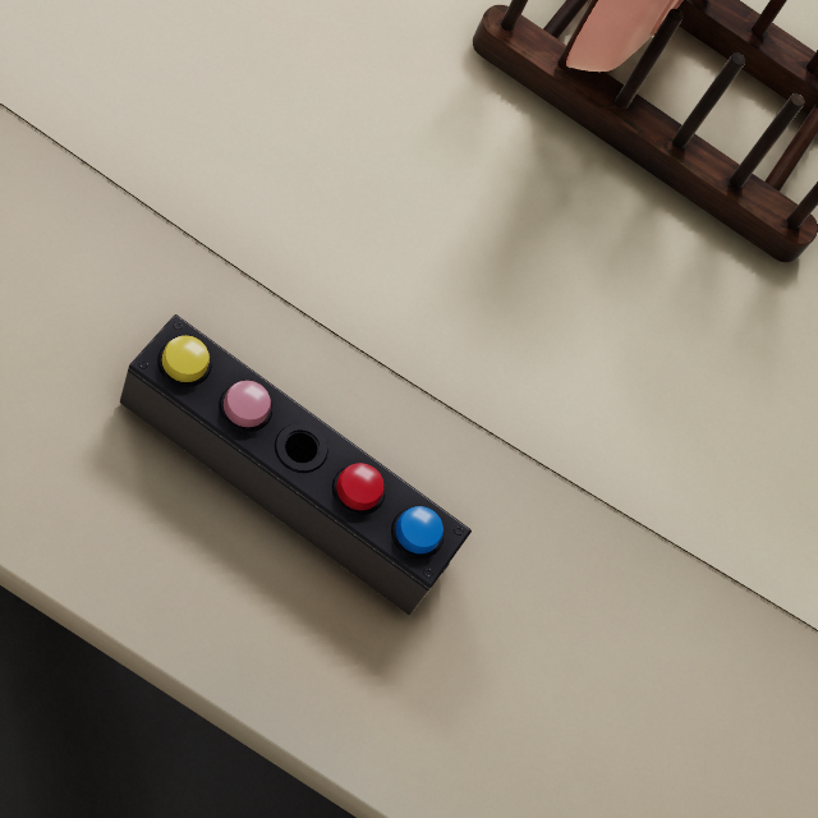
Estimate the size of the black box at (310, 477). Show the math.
True size ~ 17.0 cm
Endpoints: (140, 352), (441, 573)
Size in pixels = sqrt((441 - 140)**2 + (573 - 352)**2) = 373 px
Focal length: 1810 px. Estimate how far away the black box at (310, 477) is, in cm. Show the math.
Distance from the camera = focal length * true size / size in pixels = 1810 * 17.0 / 373 = 82.5 cm
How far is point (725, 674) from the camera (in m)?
0.88
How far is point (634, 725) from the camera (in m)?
0.85
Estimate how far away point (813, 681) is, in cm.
88.7
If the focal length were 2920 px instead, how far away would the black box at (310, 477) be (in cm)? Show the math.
Distance from the camera = focal length * true size / size in pixels = 2920 * 17.0 / 373 = 133.1 cm
